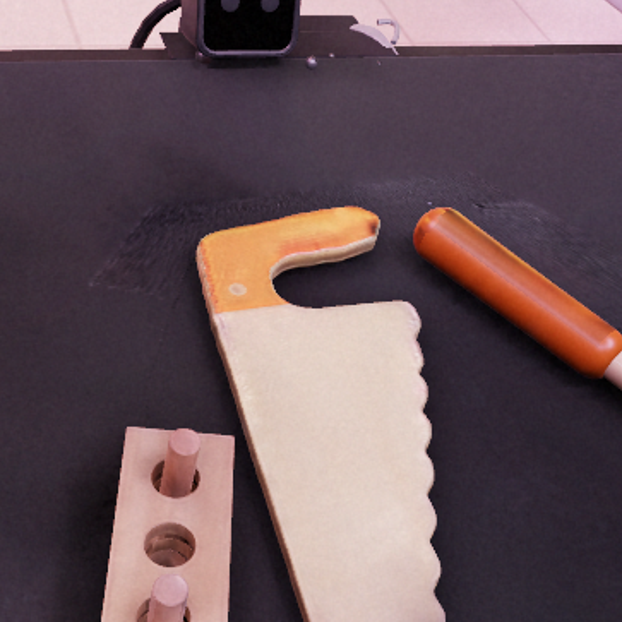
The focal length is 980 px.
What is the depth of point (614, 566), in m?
0.291
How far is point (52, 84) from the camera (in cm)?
40.2
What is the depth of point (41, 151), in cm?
37.2
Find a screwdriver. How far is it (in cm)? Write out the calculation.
Location: (540, 316)
Opposite edges: (587, 376), (619, 332)
Apparent span = sqrt((619 - 587)^2 + (376 - 332)^2) = 54 px
Actual span ≈ 1.8 cm
Depth = focal length * actual span / apparent span = 980 * 1.8 / 54 = 32.7 cm
